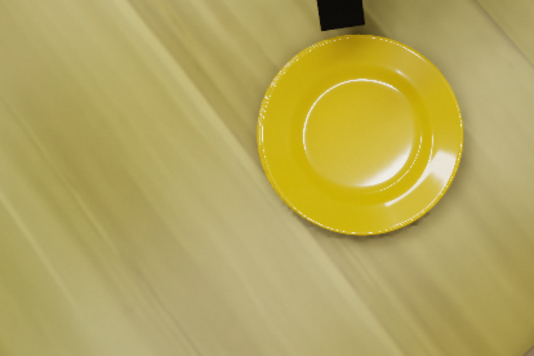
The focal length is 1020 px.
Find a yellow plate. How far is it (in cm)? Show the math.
Pixel: (334, 134)
Edges: (259, 135), (463, 135)
Apparent size = 463 - 259 = 204 px
Real size ≈ 14.5 cm
Depth = focal length × real size / apparent size = 1020 × 14.5 / 204 = 72.5 cm
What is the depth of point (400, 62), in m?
0.75
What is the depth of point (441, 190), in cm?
72.0
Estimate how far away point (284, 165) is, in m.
0.74
